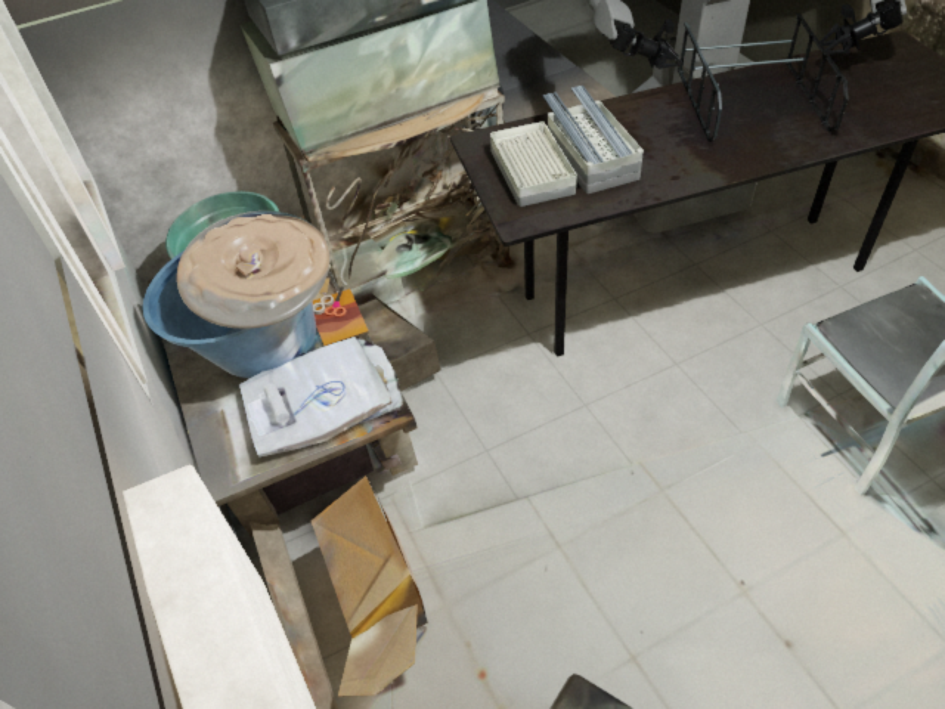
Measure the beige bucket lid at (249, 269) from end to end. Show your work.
True size ≈ 42.1 cm
Edge pixels: (177, 269), (329, 269)
Size in pixels = 329 - 177 = 152 px
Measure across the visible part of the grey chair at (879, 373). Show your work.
True size ≈ 39.8 cm
Edge pixels: (823, 320), (925, 417)
Size in pixels = √((925 - 823)² + (417 - 320)²) = 141 px
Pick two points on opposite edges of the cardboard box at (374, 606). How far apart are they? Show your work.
True size ≈ 54.3 cm
Edge pixels: (355, 483), (387, 685)
Size in pixels = √((387 - 355)² + (685 - 483)²) = 205 px
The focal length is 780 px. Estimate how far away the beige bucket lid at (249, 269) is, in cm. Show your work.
Depth = focal length · true size / size in pixels = 780 · 42.1 / 152 = 216.0 cm
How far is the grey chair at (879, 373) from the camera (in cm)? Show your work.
Depth = focal length · true size / size in pixels = 780 · 39.8 / 141 = 220.2 cm
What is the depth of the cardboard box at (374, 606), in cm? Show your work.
Depth = focal length · true size / size in pixels = 780 · 54.3 / 205 = 206.6 cm
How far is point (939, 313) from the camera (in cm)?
242.7
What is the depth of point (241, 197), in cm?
265.9
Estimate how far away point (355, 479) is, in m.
2.578
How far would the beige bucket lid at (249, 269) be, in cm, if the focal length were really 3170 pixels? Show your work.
Depth = focal length · true size / size in pixels = 3170 · 42.1 / 152 = 878.0 cm
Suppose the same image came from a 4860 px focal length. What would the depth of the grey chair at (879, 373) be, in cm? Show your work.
Depth = focal length · true size / size in pixels = 4860 · 39.8 / 141 = 1371.8 cm
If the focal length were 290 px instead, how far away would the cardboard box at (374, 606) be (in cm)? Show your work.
Depth = focal length · true size / size in pixels = 290 · 54.3 / 205 = 76.8 cm
